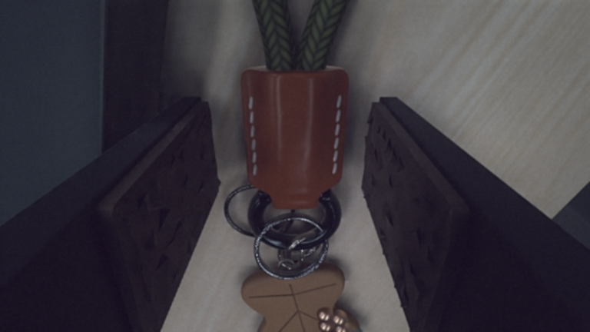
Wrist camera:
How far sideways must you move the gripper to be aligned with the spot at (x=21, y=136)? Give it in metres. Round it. left 0.07
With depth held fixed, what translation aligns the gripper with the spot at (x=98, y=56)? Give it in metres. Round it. left 0.05; up 0.02
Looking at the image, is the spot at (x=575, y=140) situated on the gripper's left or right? right
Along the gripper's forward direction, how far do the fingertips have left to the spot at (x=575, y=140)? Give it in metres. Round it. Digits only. 0.01
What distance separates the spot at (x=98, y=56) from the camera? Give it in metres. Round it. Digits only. 0.08
